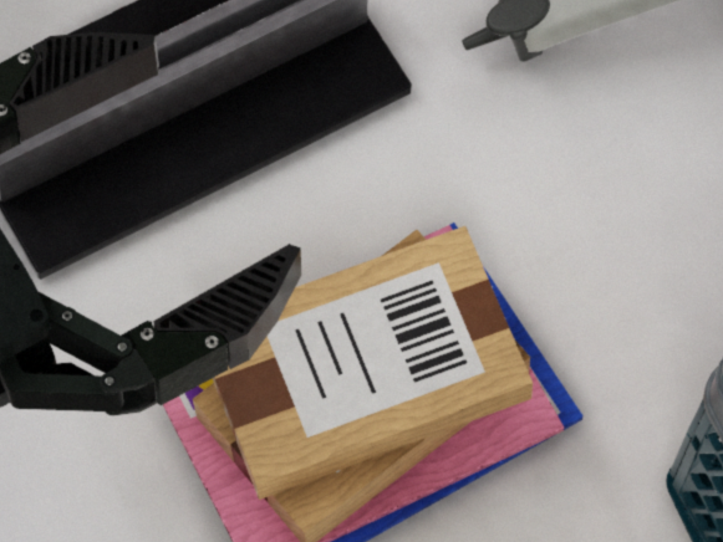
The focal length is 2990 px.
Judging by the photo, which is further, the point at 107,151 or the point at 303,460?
the point at 107,151

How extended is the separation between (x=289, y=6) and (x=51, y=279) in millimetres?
176

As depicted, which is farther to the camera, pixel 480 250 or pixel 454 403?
pixel 480 250

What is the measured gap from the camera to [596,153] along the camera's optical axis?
58.63 inches

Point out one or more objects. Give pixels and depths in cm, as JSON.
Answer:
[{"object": "flat blue rectangle", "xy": [361, 533], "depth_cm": 140.2}, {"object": "carton", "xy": [294, 507], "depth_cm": 137.3}]

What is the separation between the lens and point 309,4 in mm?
1464

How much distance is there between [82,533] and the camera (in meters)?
1.405

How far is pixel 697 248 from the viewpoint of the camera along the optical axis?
146.9 centimetres

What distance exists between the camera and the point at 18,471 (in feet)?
4.649

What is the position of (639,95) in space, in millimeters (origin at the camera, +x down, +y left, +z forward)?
(-88, -139, 1502)

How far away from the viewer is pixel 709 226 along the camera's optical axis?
1474mm

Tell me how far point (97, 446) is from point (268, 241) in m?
0.134

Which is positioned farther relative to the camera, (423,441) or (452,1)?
(452,1)

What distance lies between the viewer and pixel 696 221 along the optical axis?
1475mm

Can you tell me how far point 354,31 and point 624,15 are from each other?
135 millimetres

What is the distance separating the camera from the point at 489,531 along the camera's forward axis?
1409 mm

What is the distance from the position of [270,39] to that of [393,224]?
10.9 centimetres

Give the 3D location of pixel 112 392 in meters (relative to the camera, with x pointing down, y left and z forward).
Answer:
(0.047, 0.097, 1.170)
